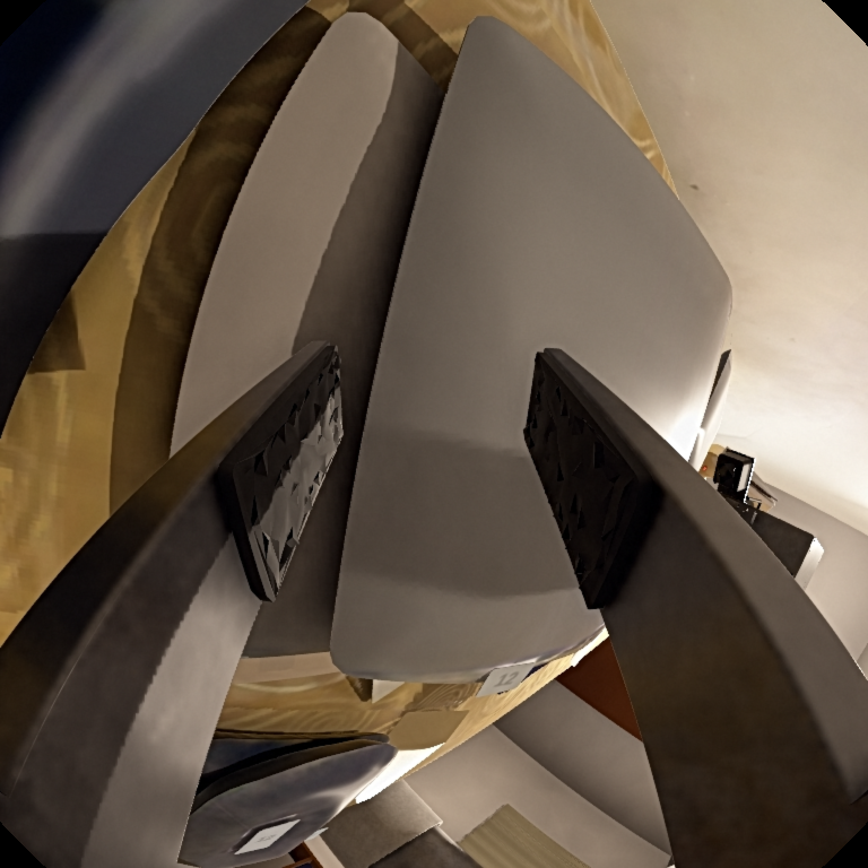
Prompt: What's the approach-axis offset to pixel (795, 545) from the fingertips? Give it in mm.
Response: 46 mm.

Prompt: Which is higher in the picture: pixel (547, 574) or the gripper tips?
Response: The gripper tips.

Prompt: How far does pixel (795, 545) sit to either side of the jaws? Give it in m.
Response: 0.238 m to the right.

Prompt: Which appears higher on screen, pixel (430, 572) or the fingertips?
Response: The fingertips.

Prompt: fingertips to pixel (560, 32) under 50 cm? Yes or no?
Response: Yes.

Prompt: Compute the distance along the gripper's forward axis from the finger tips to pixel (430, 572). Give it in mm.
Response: 15 mm.

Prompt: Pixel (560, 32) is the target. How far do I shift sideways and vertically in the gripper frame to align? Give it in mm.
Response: 66 mm to the right, 165 mm up.

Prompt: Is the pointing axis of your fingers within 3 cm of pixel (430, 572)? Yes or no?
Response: No.

